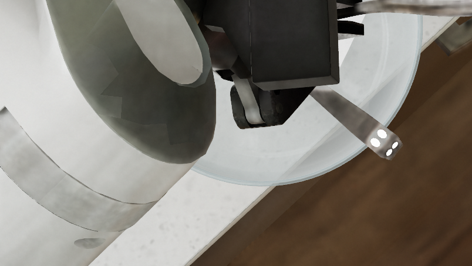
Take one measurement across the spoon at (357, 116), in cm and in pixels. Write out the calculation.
Physical span ≈ 1.4 cm
Edge pixels: (348, 129), (363, 110)
Apparent span = √((363 − 348)² + (129 − 110)²) = 24 px
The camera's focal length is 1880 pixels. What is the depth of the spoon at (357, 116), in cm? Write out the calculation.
Depth = focal length × physical span ÷ apparent span = 1880 × 1.4 ÷ 24 = 109.7 cm
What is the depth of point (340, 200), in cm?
201.9
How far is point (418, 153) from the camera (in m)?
2.024
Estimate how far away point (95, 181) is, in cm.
74.3
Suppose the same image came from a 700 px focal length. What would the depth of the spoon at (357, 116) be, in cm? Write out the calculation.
Depth = focal length × physical span ÷ apparent span = 700 × 1.4 ÷ 24 = 40.8 cm
